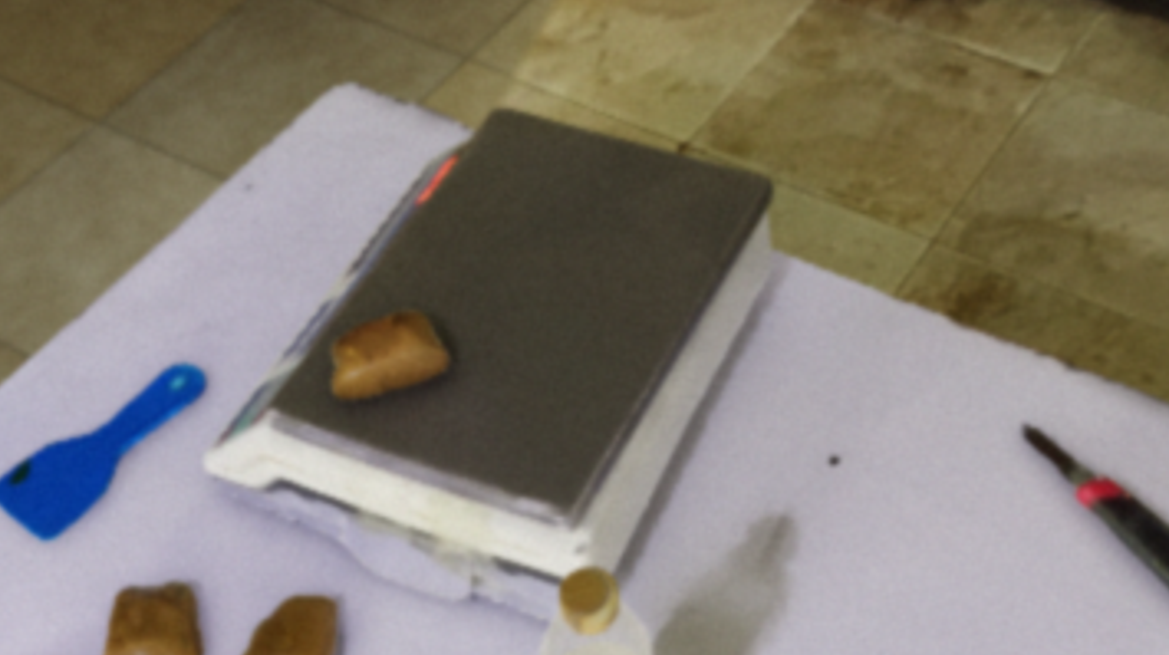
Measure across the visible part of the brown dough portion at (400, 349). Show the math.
Actual size ≈ 7.0 cm
Opposite edges: (336, 370), (437, 337)
Size in the image = √((437 - 336)² + (370 - 337)²) = 106 px
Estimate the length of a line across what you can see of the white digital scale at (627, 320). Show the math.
Actual size ≈ 37.2 cm
Opposite edges: (378, 572), (607, 135)
Size in the image = √((607 - 378)² + (572 - 135)²) = 493 px
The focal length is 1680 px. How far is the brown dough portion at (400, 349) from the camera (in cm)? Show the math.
Depth = focal length · actual size / size in the image = 1680 · 7.0 / 106 = 110.9 cm
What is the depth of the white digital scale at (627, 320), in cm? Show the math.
Depth = focal length · actual size / size in the image = 1680 · 37.2 / 493 = 126.8 cm
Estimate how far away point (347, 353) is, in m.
1.113
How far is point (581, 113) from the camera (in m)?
2.880
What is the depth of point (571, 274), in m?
1.184
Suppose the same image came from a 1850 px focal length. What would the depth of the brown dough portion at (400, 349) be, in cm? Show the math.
Depth = focal length · actual size / size in the image = 1850 · 7.0 / 106 = 122.2 cm
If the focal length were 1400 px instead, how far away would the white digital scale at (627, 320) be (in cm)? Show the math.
Depth = focal length · actual size / size in the image = 1400 · 37.2 / 493 = 105.6 cm
